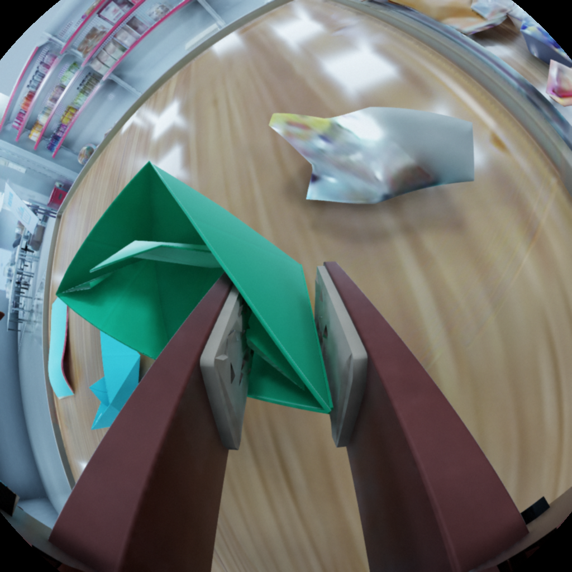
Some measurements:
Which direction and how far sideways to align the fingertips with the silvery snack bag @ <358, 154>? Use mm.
Right 51 mm
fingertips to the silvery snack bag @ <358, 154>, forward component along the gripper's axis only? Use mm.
110 mm
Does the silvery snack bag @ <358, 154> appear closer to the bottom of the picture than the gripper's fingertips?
No
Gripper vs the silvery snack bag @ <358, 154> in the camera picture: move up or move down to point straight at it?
Up
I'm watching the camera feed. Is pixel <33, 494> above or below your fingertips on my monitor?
Below
